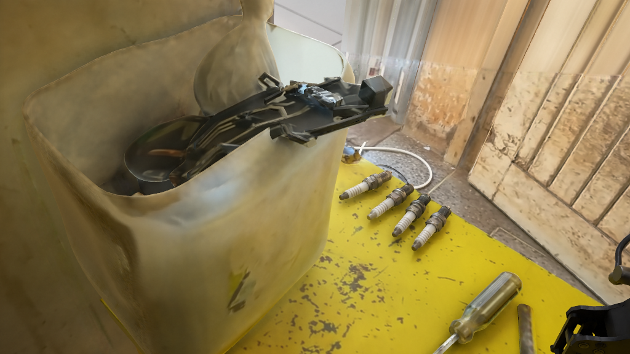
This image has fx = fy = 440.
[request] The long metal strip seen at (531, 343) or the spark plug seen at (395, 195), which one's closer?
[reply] The long metal strip.
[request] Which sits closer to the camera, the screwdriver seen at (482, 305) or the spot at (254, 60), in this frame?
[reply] The spot at (254, 60) is nearer.
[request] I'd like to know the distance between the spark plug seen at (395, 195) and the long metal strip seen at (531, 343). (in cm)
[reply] It's about 22.3 cm.
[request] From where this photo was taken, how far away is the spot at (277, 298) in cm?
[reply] Close to 42.7 cm.
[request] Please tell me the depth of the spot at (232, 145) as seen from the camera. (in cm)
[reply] It's 27.4 cm away.
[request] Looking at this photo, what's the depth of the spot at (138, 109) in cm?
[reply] That's 36.7 cm.
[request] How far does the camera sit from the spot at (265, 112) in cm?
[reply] Roughly 29.6 cm.
